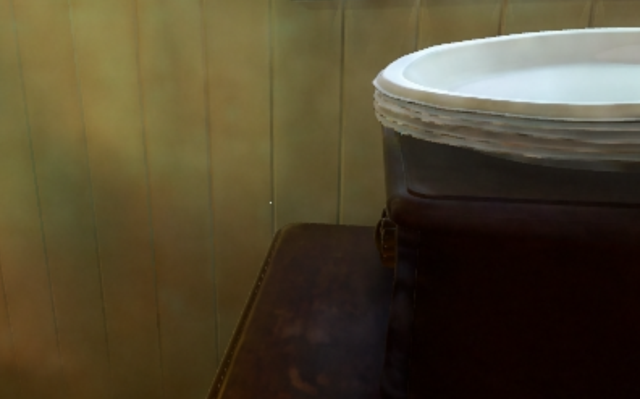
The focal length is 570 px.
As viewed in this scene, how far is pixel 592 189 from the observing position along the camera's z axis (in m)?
0.28

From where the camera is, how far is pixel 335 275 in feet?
1.47

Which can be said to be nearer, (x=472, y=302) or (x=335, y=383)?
(x=472, y=302)

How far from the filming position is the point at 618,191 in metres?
0.28

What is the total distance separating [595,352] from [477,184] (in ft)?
0.30

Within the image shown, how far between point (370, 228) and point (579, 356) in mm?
266

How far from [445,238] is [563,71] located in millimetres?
224

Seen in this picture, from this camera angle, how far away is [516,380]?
29.0cm

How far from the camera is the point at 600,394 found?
11.35 inches

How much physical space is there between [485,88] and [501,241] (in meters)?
0.17

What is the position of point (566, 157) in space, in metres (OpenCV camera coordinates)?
(0.099, -0.018, 0.248)

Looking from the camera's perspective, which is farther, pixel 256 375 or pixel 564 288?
pixel 256 375

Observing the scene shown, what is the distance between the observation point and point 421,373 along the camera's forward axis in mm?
294

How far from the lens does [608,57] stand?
0.43 m

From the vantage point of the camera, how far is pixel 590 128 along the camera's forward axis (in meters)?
0.24

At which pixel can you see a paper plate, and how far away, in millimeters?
(581,81), 393 millimeters

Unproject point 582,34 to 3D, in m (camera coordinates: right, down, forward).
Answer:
(0.190, -0.122, 0.444)

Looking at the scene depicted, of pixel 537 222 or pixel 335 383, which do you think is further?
pixel 335 383
